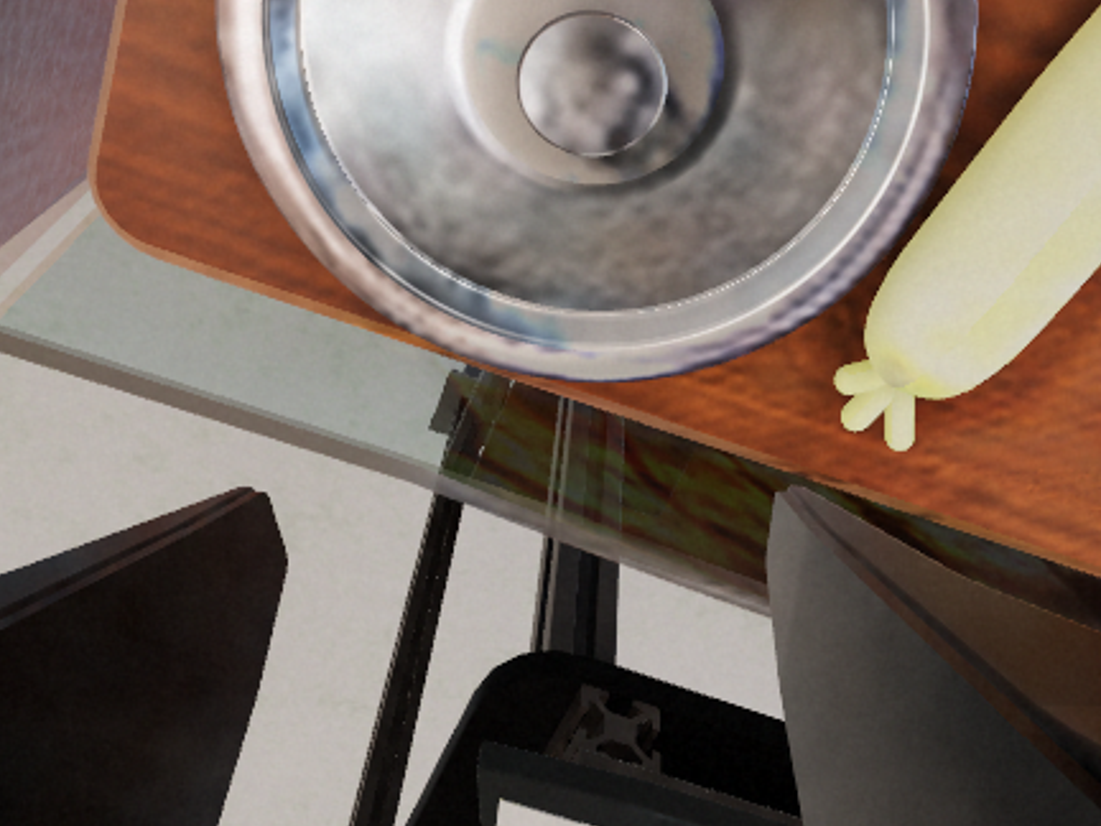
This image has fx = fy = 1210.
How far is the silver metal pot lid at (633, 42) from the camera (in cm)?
16.1
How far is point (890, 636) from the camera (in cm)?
7.0
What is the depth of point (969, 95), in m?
0.168
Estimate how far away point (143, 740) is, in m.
0.085
